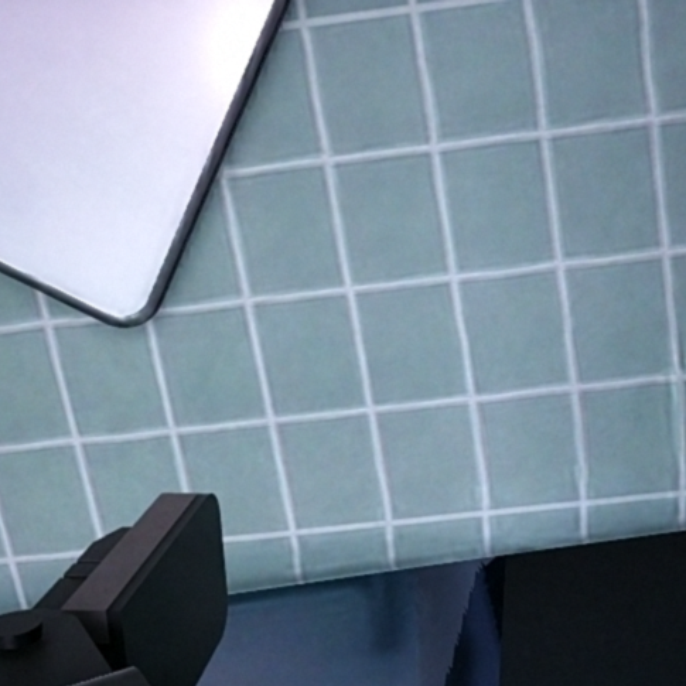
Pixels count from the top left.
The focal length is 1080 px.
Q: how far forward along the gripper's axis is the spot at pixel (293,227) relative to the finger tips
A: 251 mm
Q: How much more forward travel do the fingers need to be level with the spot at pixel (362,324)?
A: 251 mm
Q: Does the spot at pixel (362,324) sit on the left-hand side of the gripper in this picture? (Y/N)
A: Y
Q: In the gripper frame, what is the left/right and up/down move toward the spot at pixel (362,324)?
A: left 57 mm and down 25 mm
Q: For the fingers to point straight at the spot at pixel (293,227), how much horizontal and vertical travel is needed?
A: left 81 mm and up 11 mm
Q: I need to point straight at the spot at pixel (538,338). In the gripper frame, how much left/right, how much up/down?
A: right 8 mm and down 31 mm
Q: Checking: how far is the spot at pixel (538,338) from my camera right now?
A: 404 mm
